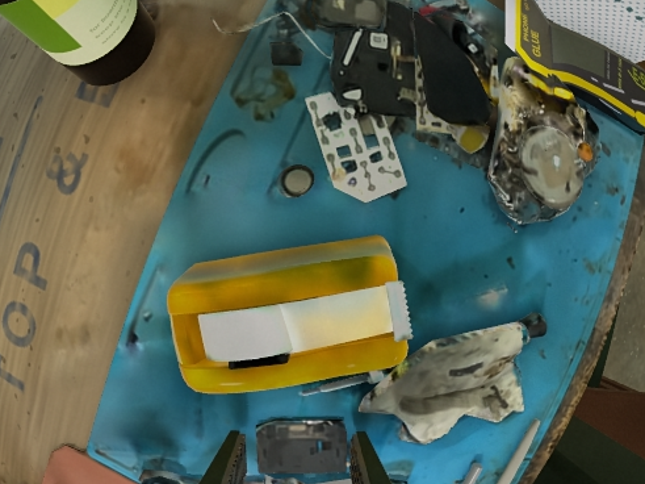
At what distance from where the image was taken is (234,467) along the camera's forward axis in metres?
0.156

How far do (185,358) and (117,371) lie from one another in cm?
6.9

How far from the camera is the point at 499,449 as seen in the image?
0.213 metres

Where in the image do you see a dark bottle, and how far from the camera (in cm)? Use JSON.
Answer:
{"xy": [97, 19], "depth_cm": 15.4}

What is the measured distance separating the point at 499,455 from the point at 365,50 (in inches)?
9.37

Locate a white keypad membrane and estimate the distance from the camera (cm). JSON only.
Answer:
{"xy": [369, 170], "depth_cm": 20.9}

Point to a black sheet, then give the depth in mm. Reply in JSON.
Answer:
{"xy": [468, 100], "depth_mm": 207}

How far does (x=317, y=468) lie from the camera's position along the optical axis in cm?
20.7

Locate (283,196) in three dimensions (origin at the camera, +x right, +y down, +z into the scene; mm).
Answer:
(-19, -22, 210)

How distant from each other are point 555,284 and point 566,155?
7.3cm

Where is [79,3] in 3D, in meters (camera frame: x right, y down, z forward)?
(-0.101, -0.101, 0.139)

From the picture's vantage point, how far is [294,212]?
0.689 ft

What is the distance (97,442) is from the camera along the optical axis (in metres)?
0.204

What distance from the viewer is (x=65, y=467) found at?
0.667 feet

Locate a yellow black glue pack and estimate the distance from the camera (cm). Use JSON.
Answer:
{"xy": [566, 59], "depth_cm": 20.0}

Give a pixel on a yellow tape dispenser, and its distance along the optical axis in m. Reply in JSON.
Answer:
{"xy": [355, 287], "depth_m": 0.169}

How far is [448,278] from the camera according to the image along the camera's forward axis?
8.37 inches

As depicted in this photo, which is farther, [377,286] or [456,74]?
[456,74]

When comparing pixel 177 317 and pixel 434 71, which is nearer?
pixel 177 317

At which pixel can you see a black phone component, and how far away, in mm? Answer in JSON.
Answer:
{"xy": [376, 88], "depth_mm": 207}

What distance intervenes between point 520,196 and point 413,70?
0.085m

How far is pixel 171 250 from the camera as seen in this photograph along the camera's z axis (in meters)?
0.208
